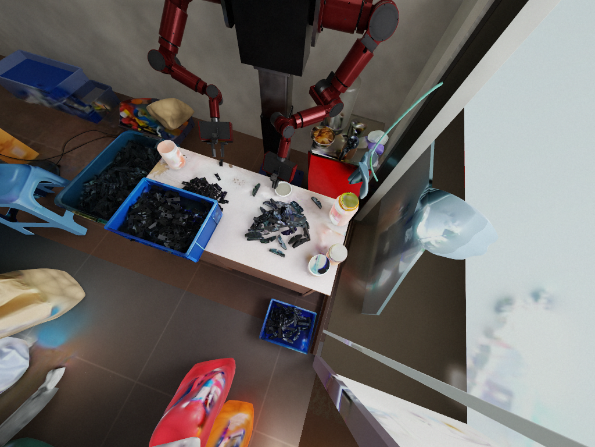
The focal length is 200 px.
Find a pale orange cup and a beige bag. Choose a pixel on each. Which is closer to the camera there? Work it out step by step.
Pale orange cup: at (174, 153), depth ≈ 95.0 cm
Beige bag: at (18, 298), depth ≈ 112.2 cm
Depths: 95.0 < 112.2
Closer to the camera: pale orange cup
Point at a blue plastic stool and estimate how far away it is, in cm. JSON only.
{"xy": [24, 188], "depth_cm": 126.5}
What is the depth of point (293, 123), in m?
0.849
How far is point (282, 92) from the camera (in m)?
1.007
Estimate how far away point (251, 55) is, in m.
0.874
